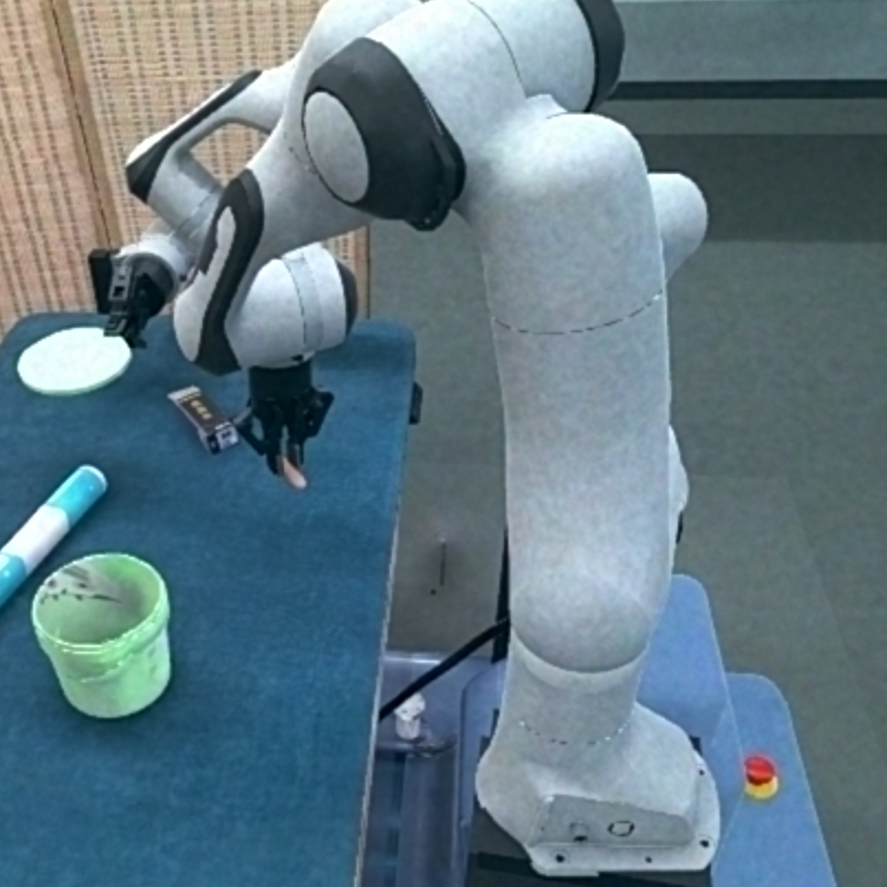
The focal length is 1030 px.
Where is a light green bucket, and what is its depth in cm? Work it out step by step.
Location: (115, 586)
Opposite edges: (101, 555), (101, 717)
Size in the image = 717 - 555 = 162 px
True size ≈ 17.7 cm
Depth = focal length × true size / size in the image = 1030 × 17.7 / 162 = 112.5 cm
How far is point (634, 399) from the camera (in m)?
0.652
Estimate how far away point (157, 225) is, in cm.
152.8
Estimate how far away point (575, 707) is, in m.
0.831
